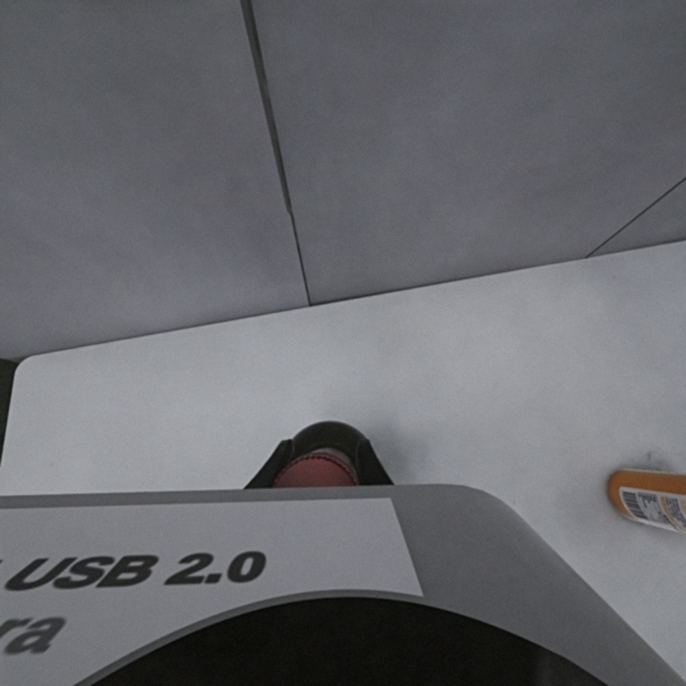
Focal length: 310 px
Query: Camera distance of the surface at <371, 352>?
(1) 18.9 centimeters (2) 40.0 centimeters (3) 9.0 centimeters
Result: (2)
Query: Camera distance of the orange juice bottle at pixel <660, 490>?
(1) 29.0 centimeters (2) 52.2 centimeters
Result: (1)
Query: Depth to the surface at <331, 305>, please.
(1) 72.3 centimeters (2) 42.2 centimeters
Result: (2)
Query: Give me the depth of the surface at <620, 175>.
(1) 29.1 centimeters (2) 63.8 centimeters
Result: (1)
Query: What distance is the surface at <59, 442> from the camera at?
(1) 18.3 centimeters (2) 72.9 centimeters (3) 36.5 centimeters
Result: (3)
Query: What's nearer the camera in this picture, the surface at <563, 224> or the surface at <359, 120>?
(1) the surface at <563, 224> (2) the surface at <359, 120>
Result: (2)
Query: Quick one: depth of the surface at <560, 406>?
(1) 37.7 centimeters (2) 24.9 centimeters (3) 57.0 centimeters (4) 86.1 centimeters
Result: (1)
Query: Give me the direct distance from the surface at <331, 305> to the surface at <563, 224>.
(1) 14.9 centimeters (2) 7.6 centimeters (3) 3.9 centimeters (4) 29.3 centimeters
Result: (4)
